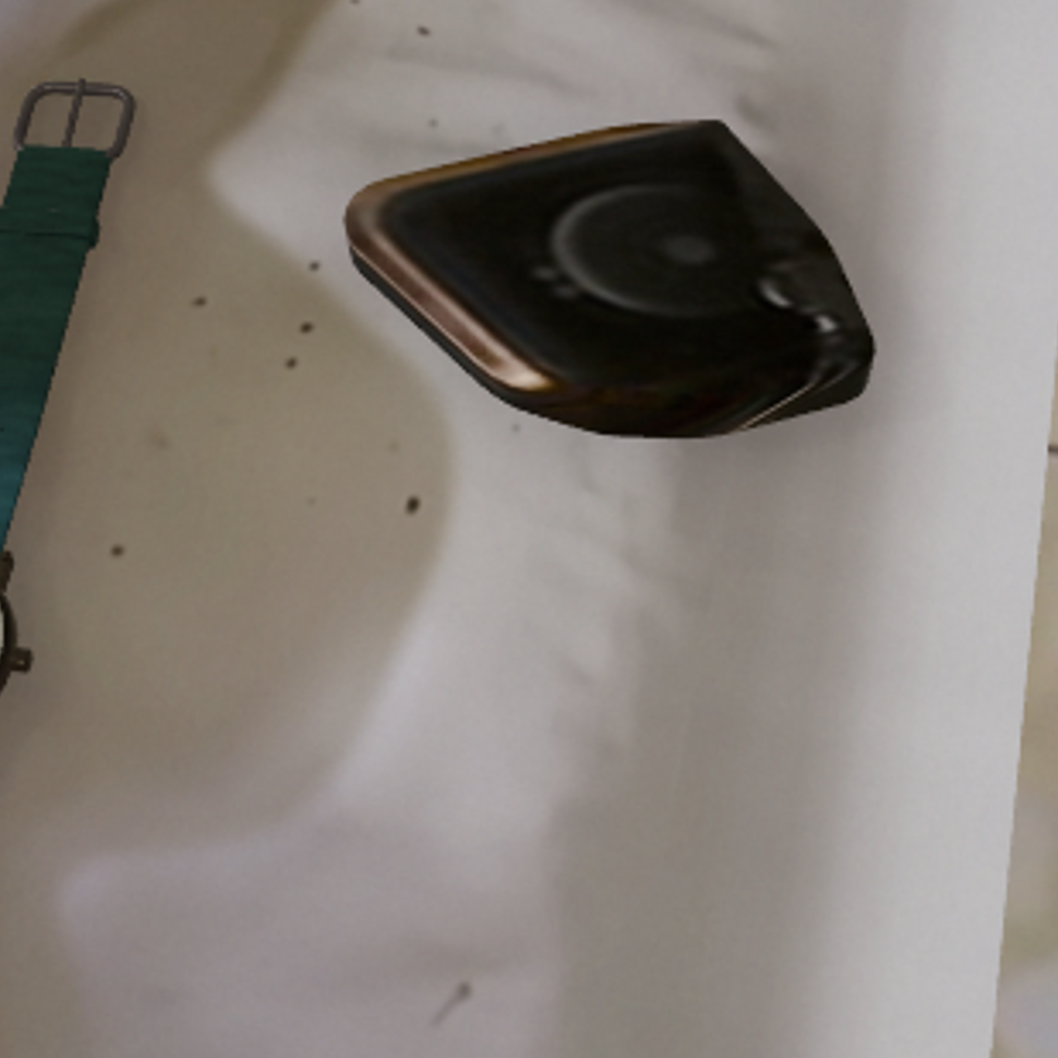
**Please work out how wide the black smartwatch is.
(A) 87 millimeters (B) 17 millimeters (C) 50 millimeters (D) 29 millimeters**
(C)

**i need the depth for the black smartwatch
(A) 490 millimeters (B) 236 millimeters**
(B)

